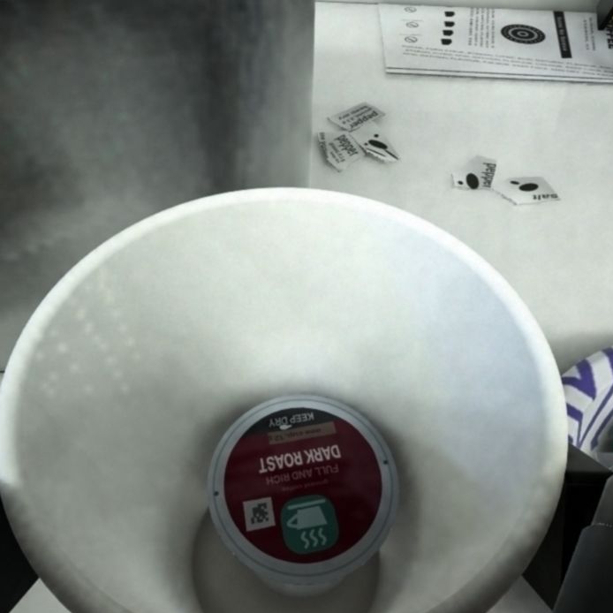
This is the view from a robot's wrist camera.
Please determine how far apart the torn sachet seen at <339, 154> and the coffee pod seen at <312, 478> are. Around 22.9cm
I want the depth gap: how far behind the coffee pod seen at <312, 478> is the printed white paper seen at <555, 54>? Around 26.8cm
What's the depth to the torn sachet seen at <339, 154>? Around 31.6cm
Please identify which of point <162, 470> and point <47, 572> is nearest the camera. Point <47, 572>
I wonder if point <321, 442> is further away from the camera than point <501, 376>. Yep
Depth of point <370, 353> from the viewer? Around 13.5cm
